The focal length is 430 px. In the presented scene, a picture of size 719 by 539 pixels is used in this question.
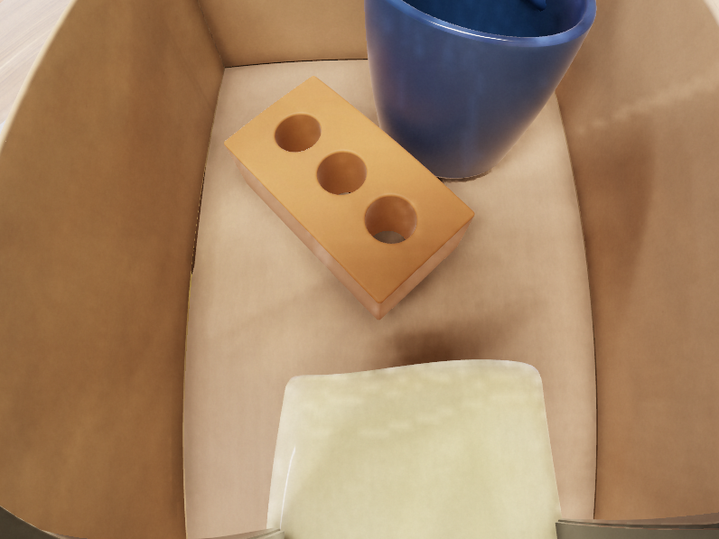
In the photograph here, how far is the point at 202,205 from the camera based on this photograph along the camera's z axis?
8.37 inches

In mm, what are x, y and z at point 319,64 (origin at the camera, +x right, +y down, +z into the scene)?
(-25, -123, 236)

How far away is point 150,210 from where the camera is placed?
163mm

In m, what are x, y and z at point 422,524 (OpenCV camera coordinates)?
(0.014, 0.056, 0.082)

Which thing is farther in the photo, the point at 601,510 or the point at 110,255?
the point at 601,510

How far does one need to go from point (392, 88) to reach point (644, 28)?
0.112 m

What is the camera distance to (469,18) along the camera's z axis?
0.598ft

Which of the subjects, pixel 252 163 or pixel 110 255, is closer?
pixel 110 255

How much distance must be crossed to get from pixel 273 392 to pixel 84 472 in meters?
0.093

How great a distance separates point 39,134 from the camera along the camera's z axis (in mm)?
95

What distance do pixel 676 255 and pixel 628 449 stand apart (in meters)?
0.085

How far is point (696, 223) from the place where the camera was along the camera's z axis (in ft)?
0.372

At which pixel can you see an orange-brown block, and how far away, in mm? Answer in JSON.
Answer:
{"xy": [387, 195], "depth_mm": 166}

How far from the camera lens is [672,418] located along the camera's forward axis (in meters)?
0.119

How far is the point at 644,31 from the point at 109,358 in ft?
0.801

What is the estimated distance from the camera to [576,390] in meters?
0.180

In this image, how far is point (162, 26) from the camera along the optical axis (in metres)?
0.155

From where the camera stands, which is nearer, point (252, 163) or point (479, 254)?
point (252, 163)
